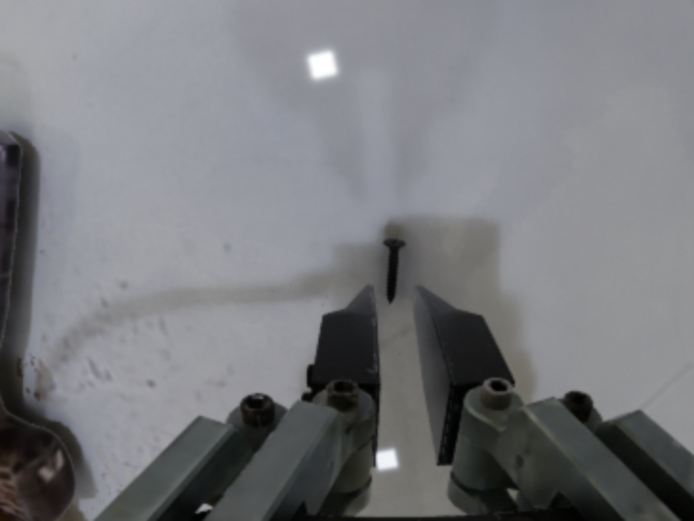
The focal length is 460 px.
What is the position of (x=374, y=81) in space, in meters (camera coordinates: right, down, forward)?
(0.010, -0.064, 0.154)

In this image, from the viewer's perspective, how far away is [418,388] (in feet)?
0.583

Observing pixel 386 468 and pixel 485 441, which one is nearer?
pixel 485 441

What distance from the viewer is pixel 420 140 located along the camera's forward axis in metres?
0.158

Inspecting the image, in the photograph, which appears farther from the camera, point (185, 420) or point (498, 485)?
point (185, 420)

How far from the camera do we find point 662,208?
15.8 centimetres

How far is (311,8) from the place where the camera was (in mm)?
149

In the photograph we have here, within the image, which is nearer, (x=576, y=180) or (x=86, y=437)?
(x=576, y=180)

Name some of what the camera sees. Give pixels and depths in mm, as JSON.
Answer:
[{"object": "cordless drill", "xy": [31, 468], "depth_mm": 155}]

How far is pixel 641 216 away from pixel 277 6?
0.534 feet

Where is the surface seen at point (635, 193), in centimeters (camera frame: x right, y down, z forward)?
(11.6, -2.8, 15.8)

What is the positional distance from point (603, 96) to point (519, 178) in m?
0.050

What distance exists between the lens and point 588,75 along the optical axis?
5.88 inches

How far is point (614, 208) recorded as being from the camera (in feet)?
0.524

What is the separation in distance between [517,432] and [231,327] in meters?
0.137

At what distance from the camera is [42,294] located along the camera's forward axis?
17.6cm

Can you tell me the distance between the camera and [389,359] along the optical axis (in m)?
0.176

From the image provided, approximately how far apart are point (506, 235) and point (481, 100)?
51mm
